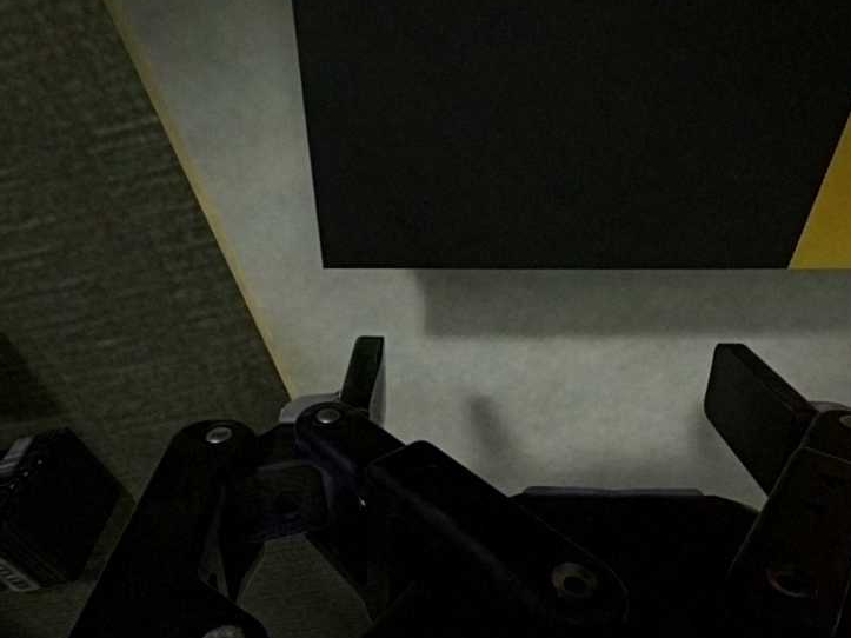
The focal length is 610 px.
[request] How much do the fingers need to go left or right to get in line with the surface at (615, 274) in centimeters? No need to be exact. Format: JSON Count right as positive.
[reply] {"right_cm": 3}
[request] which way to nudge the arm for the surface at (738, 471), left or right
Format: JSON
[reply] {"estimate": "right"}
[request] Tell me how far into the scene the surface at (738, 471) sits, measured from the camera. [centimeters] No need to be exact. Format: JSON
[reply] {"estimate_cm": 28}
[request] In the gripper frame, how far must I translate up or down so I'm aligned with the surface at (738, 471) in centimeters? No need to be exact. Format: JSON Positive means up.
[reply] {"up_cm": -10}
